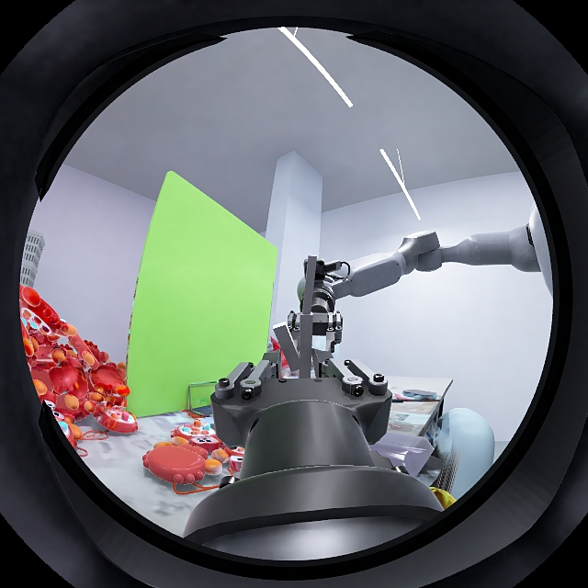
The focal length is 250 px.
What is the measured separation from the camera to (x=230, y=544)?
28mm

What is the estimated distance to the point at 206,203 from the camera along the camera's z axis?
66.7cm

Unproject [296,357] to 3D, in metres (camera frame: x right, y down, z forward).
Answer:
(0.002, 0.059, 0.228)

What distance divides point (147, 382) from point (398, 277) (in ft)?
2.140

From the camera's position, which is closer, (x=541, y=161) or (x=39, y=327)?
(x=541, y=161)

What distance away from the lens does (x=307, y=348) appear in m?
0.225

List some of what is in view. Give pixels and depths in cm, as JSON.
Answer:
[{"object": "heaped red crab toy", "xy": [62, 376], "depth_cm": 29.0}, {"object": "green divider board", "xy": [197, 252], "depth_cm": 64.7}]

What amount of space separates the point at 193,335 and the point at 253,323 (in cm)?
29.5

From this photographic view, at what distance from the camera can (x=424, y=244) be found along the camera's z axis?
24.05 inches

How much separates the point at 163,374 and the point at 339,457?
0.589m

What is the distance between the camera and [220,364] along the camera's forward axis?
2.373 feet

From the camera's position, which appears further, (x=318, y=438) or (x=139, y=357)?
(x=139, y=357)

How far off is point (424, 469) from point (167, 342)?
1.962ft

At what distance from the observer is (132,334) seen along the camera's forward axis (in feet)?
1.497

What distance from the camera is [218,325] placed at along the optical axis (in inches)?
28.50

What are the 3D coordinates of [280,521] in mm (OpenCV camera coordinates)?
(-2, 38, 30)

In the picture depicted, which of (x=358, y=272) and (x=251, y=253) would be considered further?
(x=251, y=253)

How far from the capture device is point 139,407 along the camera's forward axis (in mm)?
449
